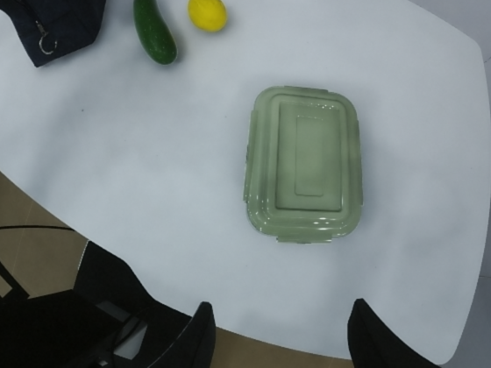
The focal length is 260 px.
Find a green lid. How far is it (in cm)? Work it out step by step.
Position in the image: (317, 152)
Edge pixels: (245, 163), (361, 167)
Size in pixels = sqrt((361 - 245)**2 + (167 - 163)**2) = 116 px
Physical size ~ 10.6 cm
Distance = focal length * physical size / size in pixels = 260 * 10.6 / 116 = 23.8 cm
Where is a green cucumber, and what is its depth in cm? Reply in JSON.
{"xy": [151, 14], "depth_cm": 28.0}
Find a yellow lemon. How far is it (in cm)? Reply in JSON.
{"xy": [215, 17], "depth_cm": 29.5}
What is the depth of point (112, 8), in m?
0.34
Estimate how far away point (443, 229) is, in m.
0.28
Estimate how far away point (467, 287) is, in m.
0.25
